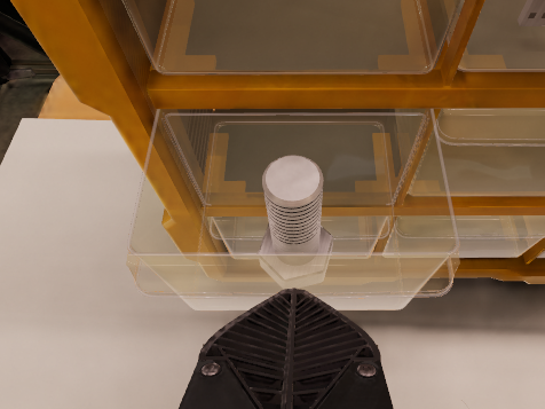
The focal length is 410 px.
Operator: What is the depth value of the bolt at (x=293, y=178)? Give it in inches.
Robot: approx. 6 inches
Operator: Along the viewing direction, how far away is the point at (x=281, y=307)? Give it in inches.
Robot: approx. 5 inches
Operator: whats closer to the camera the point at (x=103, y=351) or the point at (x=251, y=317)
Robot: the point at (x=251, y=317)
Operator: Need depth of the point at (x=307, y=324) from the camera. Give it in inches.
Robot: approx. 5 inches
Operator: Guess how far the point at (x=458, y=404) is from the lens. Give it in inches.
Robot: approx. 11 inches
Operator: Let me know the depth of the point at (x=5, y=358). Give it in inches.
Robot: approx. 13 inches
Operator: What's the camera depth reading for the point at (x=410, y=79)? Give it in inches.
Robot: approx. 6 inches
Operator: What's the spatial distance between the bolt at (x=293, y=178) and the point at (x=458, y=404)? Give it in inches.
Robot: approx. 10 inches
